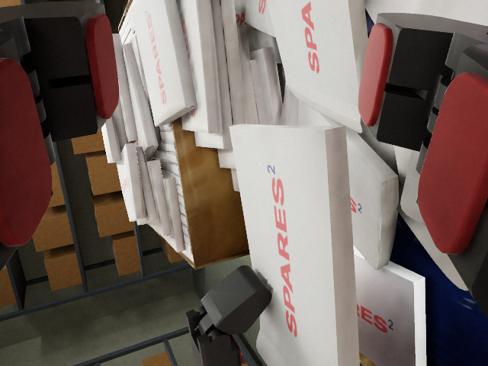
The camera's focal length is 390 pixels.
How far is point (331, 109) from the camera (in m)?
0.393
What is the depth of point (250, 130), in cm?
32.0
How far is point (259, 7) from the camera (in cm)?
48.1
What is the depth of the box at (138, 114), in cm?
71.2
